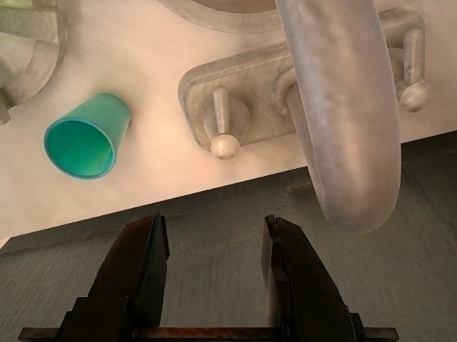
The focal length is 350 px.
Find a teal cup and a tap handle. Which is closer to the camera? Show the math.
Teal cup: pixel (86, 144), depth: about 23.0 cm
Tap handle: pixel (218, 123), depth: about 18.8 cm
Depths: 18.8 < 23.0
Answer: tap handle
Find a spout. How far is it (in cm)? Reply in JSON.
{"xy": [338, 117], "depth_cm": 7.0}
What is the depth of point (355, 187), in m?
0.078
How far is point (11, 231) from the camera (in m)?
0.306
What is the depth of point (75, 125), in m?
0.226
